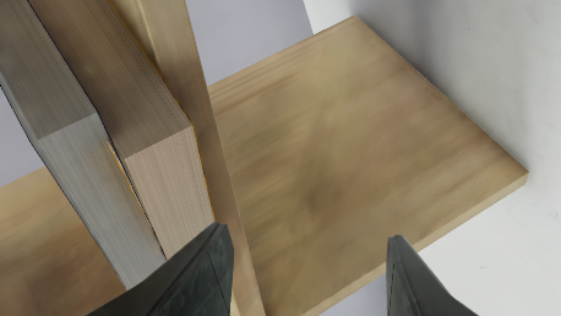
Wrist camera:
In the photo, point (428, 72) is found to the right of the gripper.
The forward distance from the fingertips along the approach axis to point (25, 252) is 144 millimetres.
In this image, point (25, 252) sits on the gripper's left.
The z-distance from the camera to point (428, 72) is 496 millimetres.
